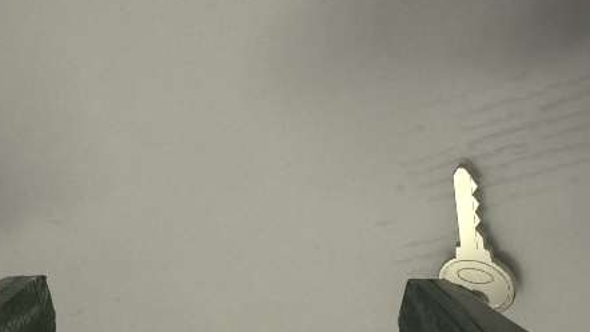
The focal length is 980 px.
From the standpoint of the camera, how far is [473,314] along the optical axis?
0.124m

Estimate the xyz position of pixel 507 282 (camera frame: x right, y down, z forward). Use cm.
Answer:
(4.3, 2.3, 19.9)

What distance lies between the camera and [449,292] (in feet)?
0.444

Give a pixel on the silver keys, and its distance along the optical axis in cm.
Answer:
(471, 260), 20.0 cm

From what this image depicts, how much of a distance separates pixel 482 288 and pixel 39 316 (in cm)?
9.7

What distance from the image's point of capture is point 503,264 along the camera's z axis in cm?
19.9

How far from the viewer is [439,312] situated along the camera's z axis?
0.420 feet

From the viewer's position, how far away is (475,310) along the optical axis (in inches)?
4.98

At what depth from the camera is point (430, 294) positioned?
0.134m

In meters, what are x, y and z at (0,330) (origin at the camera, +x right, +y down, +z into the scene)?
(-0.038, 0.021, 0.125)

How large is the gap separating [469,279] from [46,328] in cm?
9.3

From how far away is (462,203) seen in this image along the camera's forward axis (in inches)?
7.62

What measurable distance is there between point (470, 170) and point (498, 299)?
0.030m

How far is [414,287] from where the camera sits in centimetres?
14.2
